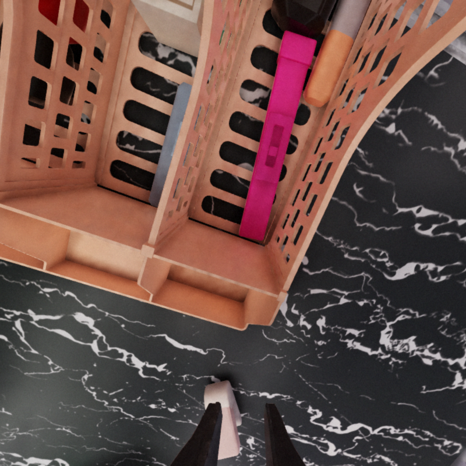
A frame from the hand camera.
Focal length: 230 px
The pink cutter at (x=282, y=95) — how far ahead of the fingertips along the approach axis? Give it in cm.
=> Measured along the approach axis, the fingertips are short of the pink cutter at (x=282, y=95) by 3.1 cm.
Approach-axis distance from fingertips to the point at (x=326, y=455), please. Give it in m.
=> In the pointing direction, the distance still to close between the jaws and the point at (x=326, y=455) is 0.174 m.
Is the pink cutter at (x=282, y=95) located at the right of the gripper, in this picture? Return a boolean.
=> True
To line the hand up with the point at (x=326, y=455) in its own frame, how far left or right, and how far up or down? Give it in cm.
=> The alignment correction needed for the point at (x=326, y=455) in the end effector's frame is 10.2 cm right and 17.8 cm down.
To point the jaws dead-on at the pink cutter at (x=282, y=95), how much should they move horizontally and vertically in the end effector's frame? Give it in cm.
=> The sideways and vertical offset from the gripper's axis to the pink cutter at (x=282, y=95) is 2.7 cm right and 21.5 cm up.
